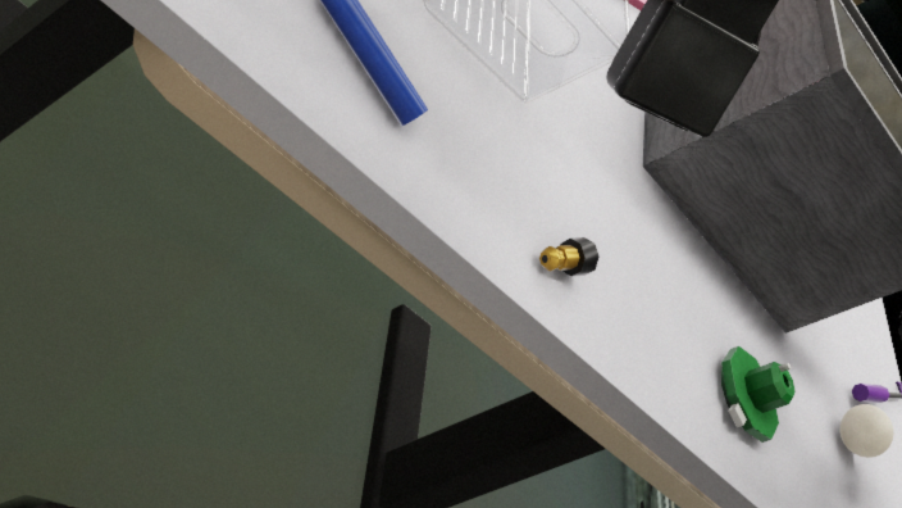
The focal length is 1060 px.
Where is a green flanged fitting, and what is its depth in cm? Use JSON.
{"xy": [743, 385], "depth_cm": 67.5}
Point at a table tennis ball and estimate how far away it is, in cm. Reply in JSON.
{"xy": [866, 432], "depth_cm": 79.6}
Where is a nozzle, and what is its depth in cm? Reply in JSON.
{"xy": [586, 257], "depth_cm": 55.6}
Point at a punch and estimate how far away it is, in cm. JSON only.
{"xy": [376, 57], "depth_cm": 48.6}
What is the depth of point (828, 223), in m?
0.737
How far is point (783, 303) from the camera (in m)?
0.793
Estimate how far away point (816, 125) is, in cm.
68.2
